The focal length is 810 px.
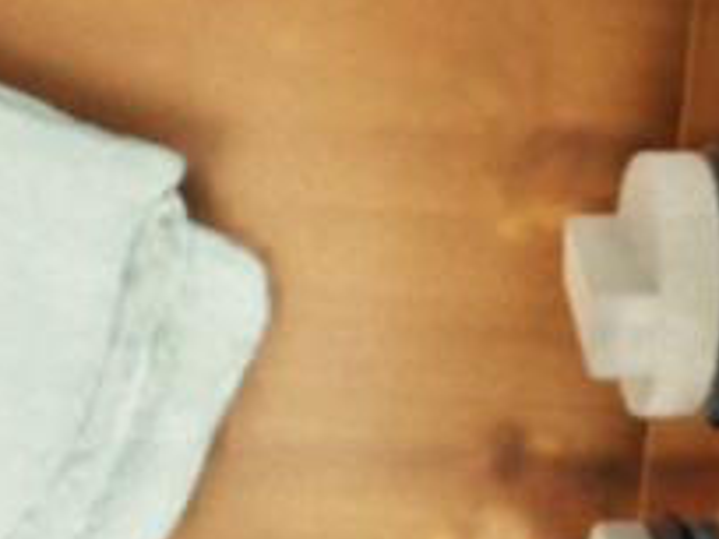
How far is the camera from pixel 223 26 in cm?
11.1

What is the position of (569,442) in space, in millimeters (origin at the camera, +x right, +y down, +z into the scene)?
(34, 27, 121)

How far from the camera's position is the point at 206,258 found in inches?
4.62

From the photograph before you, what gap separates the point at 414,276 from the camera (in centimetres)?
11.7

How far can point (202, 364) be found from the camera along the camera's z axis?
0.122 metres

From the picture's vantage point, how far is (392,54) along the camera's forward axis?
10.8 centimetres

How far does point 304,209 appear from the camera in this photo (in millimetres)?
116

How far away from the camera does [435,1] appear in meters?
0.105

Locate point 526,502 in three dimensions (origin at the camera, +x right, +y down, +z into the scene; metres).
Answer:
(0.028, 0.038, 0.126)

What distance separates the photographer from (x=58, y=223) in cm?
11.1

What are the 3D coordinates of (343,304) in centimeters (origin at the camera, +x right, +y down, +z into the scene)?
(-0.1, 0.6, 12.0)

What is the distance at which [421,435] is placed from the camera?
0.125 m
